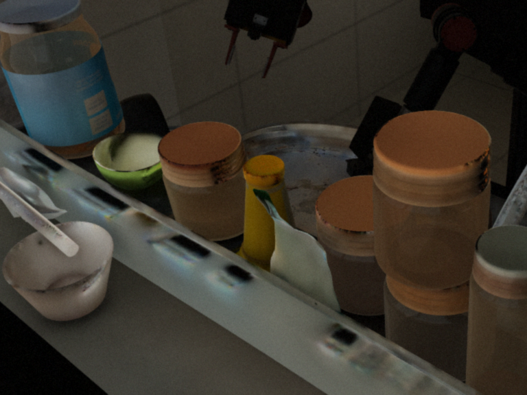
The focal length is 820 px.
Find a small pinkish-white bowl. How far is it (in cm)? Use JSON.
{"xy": [39, 278], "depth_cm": 62.2}
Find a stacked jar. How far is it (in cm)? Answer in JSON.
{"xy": [423, 195], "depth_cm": 42.0}
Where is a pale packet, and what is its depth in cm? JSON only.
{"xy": [301, 254], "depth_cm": 52.8}
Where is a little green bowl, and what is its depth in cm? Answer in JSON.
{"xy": [123, 149], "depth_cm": 71.8}
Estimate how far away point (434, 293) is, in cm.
46.0
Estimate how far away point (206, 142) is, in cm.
61.2
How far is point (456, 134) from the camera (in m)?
0.438
